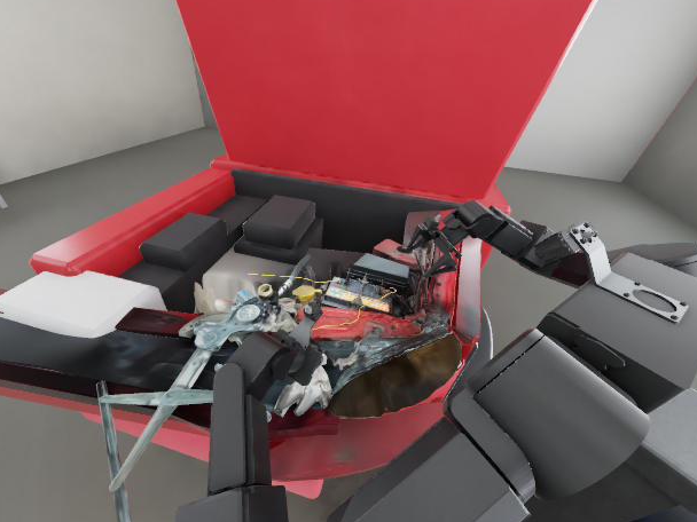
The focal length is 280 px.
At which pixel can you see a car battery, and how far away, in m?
[331, 299], 0.940 m

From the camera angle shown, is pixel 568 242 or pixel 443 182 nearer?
pixel 568 242

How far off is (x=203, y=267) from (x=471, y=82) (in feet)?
4.059

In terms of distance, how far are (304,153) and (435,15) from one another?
0.736m

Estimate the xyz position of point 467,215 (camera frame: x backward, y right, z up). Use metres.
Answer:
(-0.711, 0.279, 0.105)

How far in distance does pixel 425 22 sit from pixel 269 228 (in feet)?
2.975

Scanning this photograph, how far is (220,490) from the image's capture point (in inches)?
11.12

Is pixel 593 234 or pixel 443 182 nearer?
pixel 593 234

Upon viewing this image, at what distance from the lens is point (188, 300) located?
3.466 ft

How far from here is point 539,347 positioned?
0.272 metres

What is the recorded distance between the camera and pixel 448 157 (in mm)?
1321

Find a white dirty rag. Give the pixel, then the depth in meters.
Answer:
(322, 389), 0.610 meters

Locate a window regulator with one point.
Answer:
(214,331)

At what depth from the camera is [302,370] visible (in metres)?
0.482

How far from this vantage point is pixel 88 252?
0.868 metres

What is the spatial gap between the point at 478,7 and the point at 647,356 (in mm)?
1089

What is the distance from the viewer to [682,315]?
34.2 centimetres

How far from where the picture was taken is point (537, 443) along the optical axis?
238 millimetres

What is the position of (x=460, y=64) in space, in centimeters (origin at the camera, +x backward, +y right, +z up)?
(-105.9, 37.9, 67.9)

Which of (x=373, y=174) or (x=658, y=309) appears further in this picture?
(x=373, y=174)
